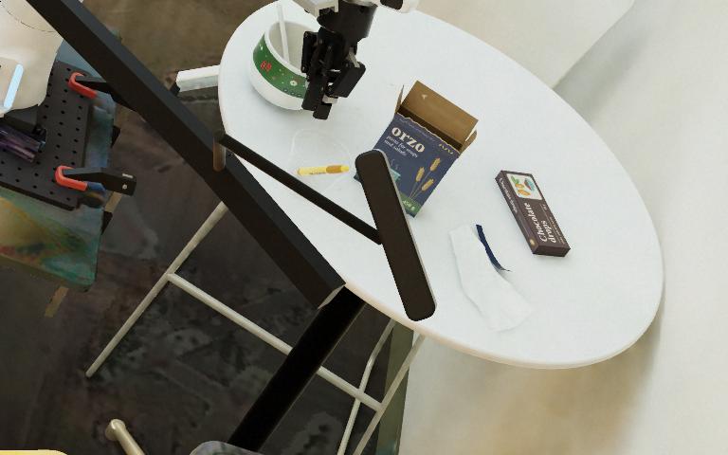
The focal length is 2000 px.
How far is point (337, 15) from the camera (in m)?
2.698
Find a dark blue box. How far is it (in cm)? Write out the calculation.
Location: (433, 120)
Opposite edges: (385, 128), (448, 170)
Span in the image = √((448 - 385)² + (170 - 128)²) = 76 px
Actual span ≈ 10.8 cm
Distance from the camera = focal length × actual span / span in the image = 2000 × 10.8 / 76 = 284.2 cm
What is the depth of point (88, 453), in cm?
372.3
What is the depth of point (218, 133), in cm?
188.6
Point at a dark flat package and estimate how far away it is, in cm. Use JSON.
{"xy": [539, 242], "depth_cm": 296.1}
